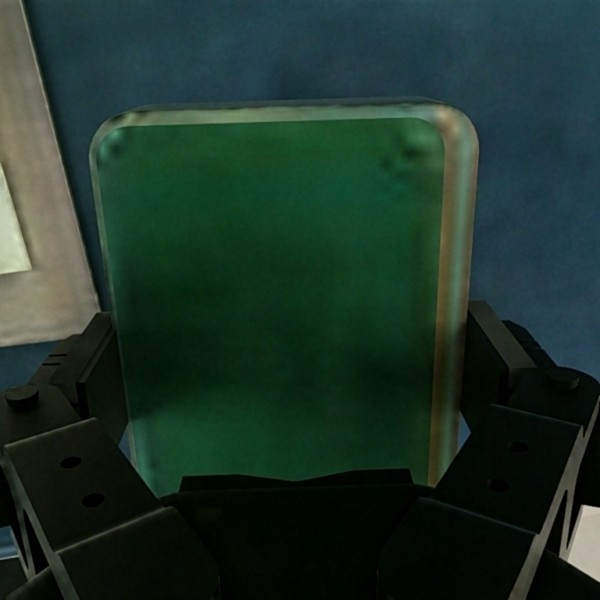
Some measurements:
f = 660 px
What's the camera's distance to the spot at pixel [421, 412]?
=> 14.4 centimeters
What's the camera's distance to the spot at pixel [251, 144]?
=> 12.3 centimeters
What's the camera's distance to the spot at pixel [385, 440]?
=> 14.6 centimeters
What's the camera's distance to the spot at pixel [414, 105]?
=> 12.1 centimeters
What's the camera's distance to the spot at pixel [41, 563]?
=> 8.9 centimeters
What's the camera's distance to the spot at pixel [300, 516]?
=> 8.0 centimeters
